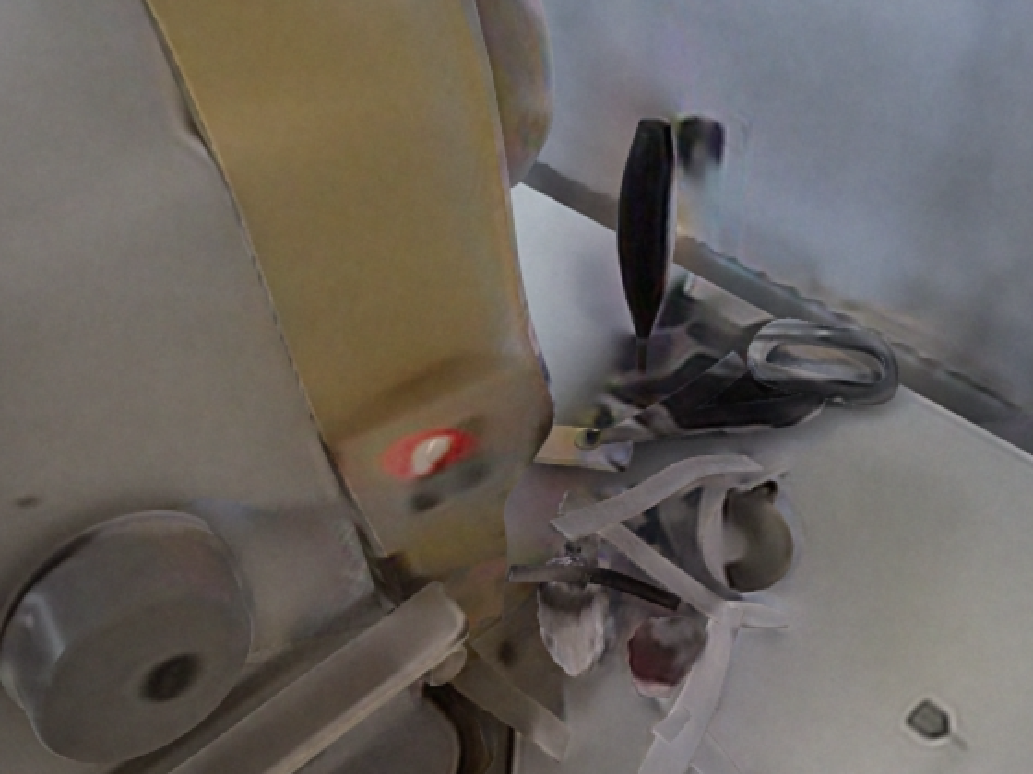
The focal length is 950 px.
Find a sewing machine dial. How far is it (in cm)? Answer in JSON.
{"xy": [141, 605], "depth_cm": 15.5}
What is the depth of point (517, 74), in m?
0.194
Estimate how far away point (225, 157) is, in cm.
14.7
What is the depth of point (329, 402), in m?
0.188
